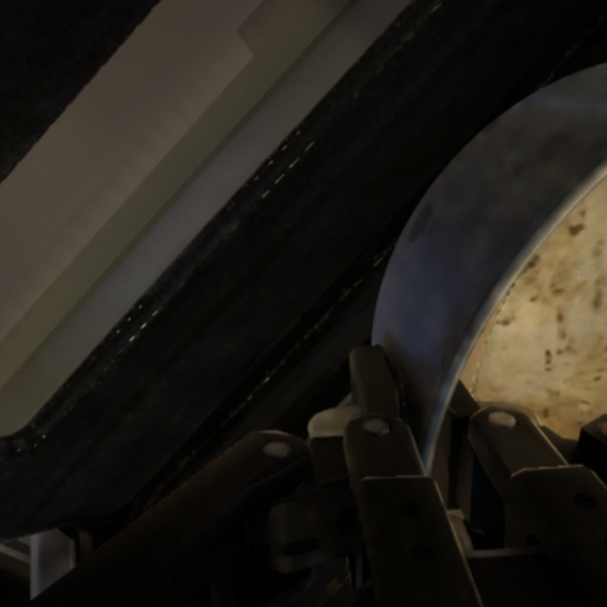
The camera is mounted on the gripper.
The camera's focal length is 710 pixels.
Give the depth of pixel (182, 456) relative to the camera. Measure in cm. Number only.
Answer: 59.1
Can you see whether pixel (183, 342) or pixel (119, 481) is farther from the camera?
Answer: pixel (119, 481)
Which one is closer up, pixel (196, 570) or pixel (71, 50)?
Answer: pixel (196, 570)
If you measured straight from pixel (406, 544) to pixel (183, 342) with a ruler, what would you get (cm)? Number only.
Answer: 32.1
